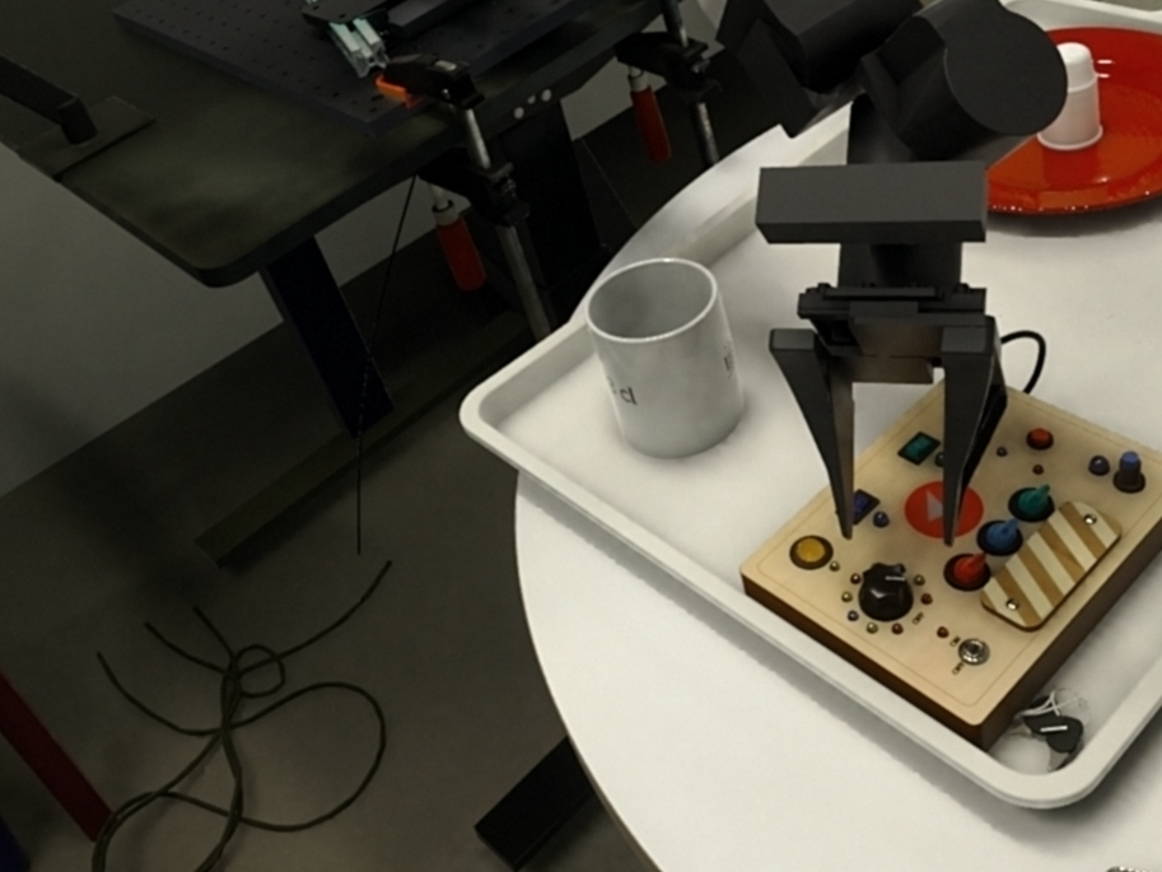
Query: Am I right that the mug located at x=649, y=367 is wider than 10 cm? (yes/no)
Result: no
Query: Estimate the actual length of the mug located at x=649, y=367. I need it in cm. Use a full sentence.
Result: Judging from the image, the mug located at x=649, y=367 is about 12.4 cm long.
Query: Estimate the real-world distance between the keys located at x=1041, y=717 and the mug located at x=649, y=367. I need it in cm. Use a full sentence.
Result: As the crow flies, the keys located at x=1041, y=717 to the mug located at x=649, y=367 is 28.0 cm.
